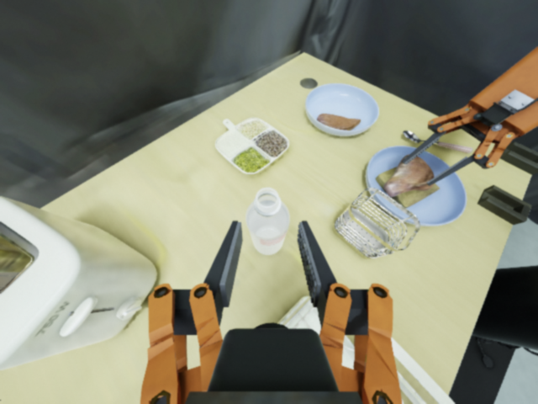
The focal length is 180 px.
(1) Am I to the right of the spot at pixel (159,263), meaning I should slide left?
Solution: Yes.
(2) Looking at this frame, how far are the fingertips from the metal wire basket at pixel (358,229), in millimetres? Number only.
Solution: 285
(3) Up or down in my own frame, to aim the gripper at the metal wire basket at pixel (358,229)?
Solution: down
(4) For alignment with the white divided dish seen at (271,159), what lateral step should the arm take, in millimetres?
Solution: 7 to the right
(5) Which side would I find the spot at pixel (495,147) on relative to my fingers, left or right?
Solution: right
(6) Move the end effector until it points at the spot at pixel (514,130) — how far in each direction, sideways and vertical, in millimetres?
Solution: 356 to the right and 73 up
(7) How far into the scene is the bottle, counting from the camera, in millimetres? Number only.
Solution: 201
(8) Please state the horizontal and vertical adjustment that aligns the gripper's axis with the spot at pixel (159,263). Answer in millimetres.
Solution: 221 to the left and 174 down
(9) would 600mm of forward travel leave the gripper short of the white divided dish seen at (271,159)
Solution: No.
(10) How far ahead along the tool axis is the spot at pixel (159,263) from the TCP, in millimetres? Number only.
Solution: 131
